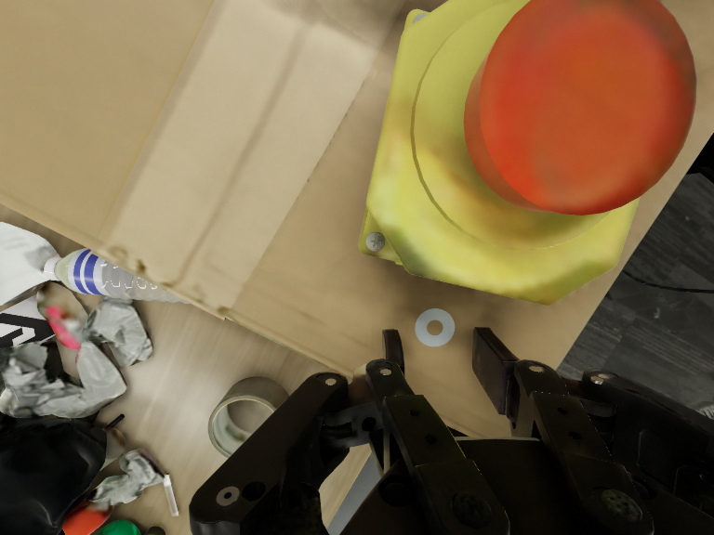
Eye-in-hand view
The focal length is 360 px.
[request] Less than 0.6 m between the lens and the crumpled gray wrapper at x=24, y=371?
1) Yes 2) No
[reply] 1) Yes
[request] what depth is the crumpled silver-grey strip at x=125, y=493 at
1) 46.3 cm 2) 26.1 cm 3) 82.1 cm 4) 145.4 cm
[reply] 1) 46.3 cm
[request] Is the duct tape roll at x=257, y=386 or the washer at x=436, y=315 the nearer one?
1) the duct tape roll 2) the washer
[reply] 2) the washer
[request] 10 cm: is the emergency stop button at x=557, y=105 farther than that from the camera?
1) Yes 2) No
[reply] 2) No
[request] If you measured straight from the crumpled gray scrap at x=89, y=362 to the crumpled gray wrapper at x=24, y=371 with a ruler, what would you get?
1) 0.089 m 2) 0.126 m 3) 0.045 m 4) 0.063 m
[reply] 4) 0.063 m
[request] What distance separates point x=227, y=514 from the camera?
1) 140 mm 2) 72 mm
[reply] 2) 72 mm
